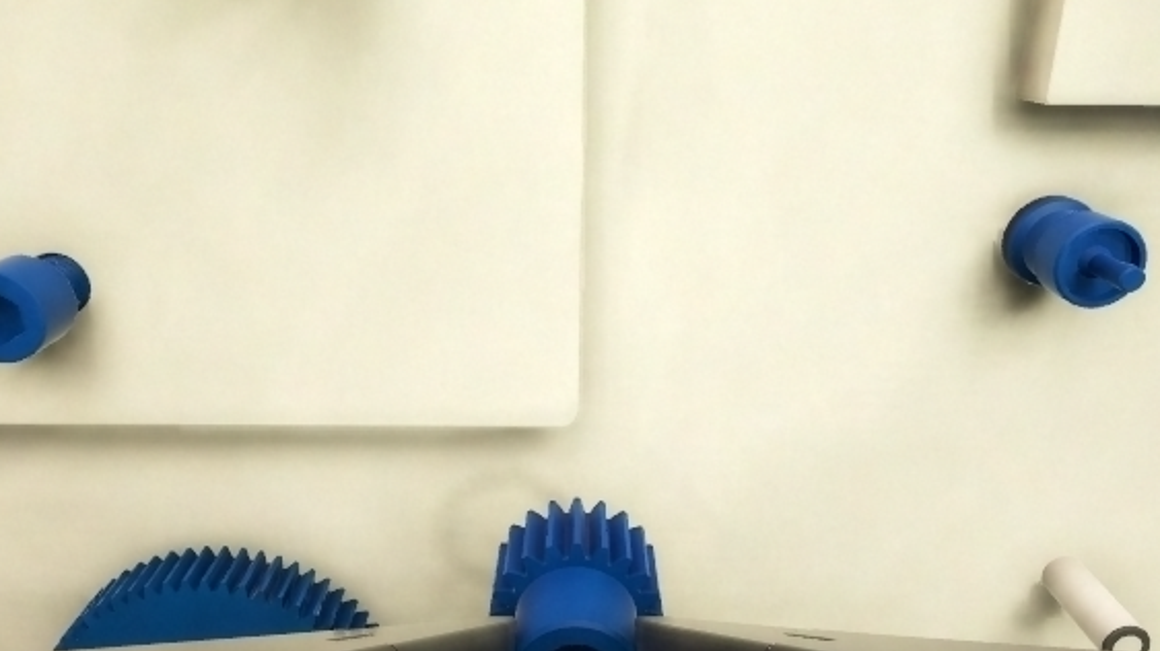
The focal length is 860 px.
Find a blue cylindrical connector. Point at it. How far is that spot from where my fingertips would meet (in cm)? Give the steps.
Where the fingertips would meet: at (585, 648), depth: about 10.7 cm
Blue cylindrical connector: at (1111, 256), depth: about 12.3 cm
Ahead = object depth - fingertip depth = 12.3 - 10.7 = 1.6 cm
Right of the fingertips: about 7.6 cm
Down from the fingertips: about -4.9 cm
Straight-line distance = sqrt(ahead^2 + right^2 + down^2) = sqrt(1.6^2 + 7.6^2 + (-4.9)^2) = 9.2 cm
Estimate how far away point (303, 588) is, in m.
0.15
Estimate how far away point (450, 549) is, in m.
0.15
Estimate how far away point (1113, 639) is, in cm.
13.8
